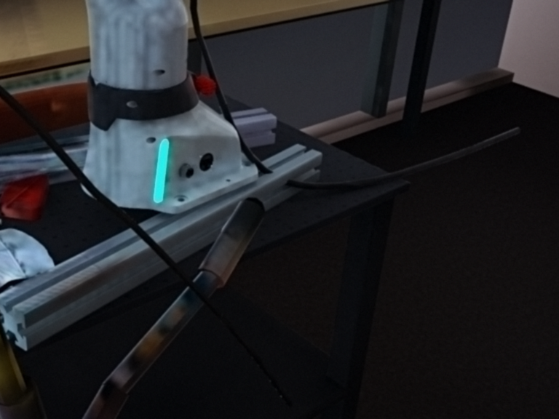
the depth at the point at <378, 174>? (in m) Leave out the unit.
1.20
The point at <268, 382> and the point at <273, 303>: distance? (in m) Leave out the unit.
0.86
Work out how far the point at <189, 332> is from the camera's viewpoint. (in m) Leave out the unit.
1.43
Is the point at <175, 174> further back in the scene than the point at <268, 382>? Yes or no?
no
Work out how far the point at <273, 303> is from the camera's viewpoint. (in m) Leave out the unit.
2.19
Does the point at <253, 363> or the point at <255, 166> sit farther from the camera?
point at <253, 363>
